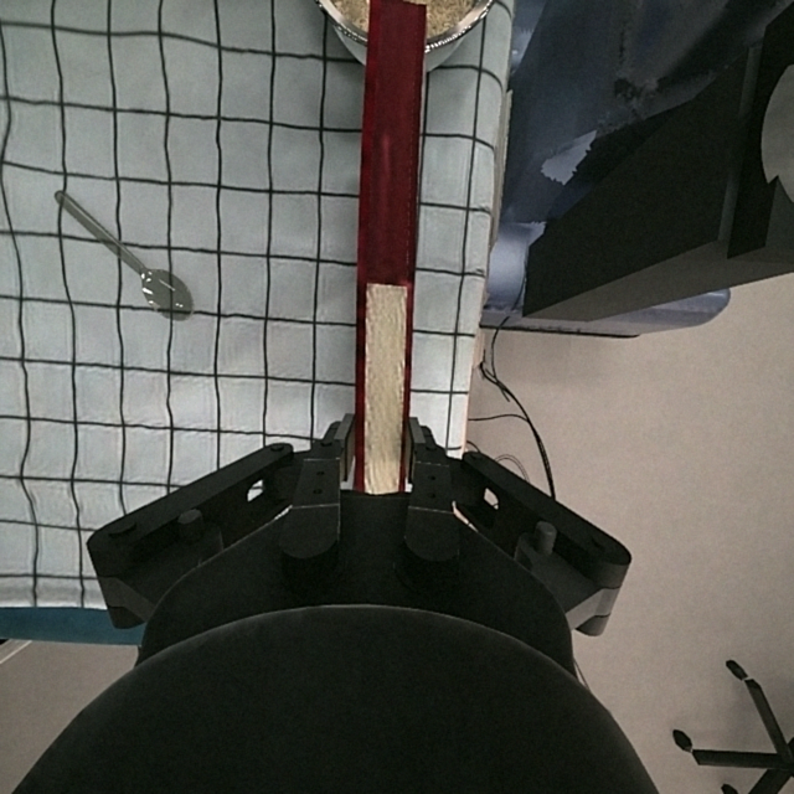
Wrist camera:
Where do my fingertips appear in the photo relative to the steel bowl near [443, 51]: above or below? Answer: The fingertips appear below the steel bowl near [443, 51] in the photo.
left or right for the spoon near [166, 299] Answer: Left.
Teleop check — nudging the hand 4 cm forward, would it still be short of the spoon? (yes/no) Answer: Yes
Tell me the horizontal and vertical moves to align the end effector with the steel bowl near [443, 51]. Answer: Roughly 4.2 cm right and 23.0 cm up.
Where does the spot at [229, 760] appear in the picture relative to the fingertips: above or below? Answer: In the picture, the spot at [229, 760] is below the fingertips.
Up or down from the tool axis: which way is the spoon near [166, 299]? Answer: Move up.
